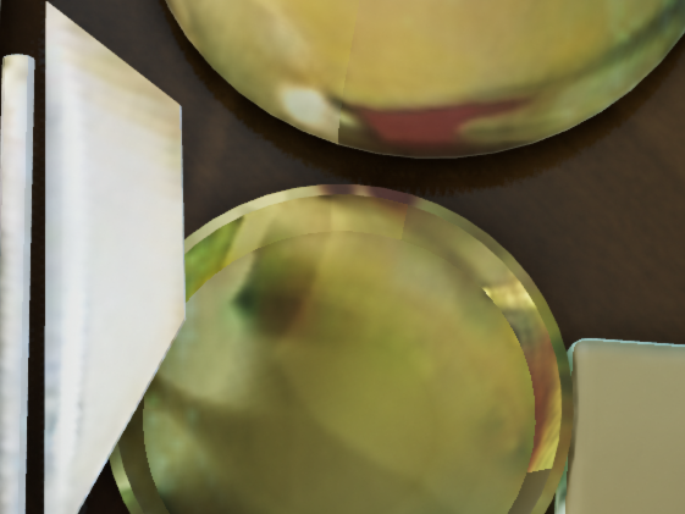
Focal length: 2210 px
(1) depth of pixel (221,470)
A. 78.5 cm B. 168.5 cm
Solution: A. 78.5 cm
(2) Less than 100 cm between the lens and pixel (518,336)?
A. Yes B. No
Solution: A. Yes
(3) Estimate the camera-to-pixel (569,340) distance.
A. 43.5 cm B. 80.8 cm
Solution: B. 80.8 cm
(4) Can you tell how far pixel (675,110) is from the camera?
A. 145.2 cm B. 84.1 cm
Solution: B. 84.1 cm
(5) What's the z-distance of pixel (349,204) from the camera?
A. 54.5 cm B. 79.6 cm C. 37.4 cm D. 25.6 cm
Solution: B. 79.6 cm
